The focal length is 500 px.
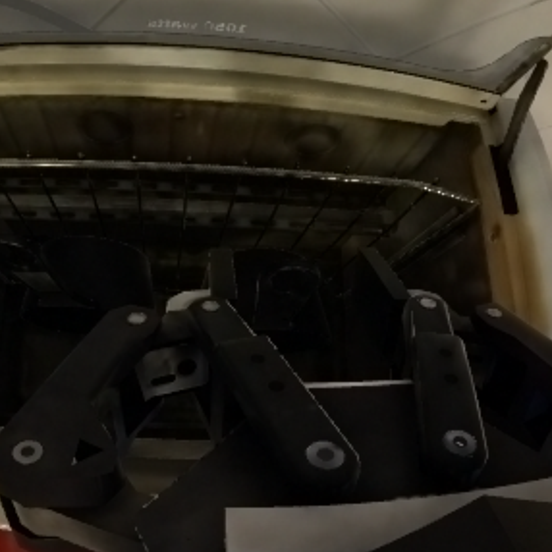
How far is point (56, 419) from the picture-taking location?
0.08m

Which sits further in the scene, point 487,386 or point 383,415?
point 487,386

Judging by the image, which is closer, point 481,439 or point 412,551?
point 412,551

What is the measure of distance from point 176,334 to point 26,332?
272 millimetres

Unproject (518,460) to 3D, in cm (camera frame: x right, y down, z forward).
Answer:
(4.8, 3.5, 8.6)

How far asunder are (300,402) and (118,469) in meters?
0.03

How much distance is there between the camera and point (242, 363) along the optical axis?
0.10 meters

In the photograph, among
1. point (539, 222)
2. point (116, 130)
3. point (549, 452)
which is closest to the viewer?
point (549, 452)

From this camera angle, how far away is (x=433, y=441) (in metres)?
0.08

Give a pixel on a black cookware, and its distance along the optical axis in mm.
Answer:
[93,269], 240 mm

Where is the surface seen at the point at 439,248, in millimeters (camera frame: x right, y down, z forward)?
(84, -14, 247)

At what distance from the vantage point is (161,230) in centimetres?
35.9

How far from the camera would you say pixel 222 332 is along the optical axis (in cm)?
11.2

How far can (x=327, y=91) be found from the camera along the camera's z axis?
0.20 meters

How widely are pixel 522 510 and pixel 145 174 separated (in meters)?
0.27

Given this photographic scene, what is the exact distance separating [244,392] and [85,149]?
202 mm

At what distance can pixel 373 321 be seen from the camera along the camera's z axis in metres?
0.15

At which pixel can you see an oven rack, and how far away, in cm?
(199, 166), 18.0 cm

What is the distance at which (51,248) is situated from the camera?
24.5cm
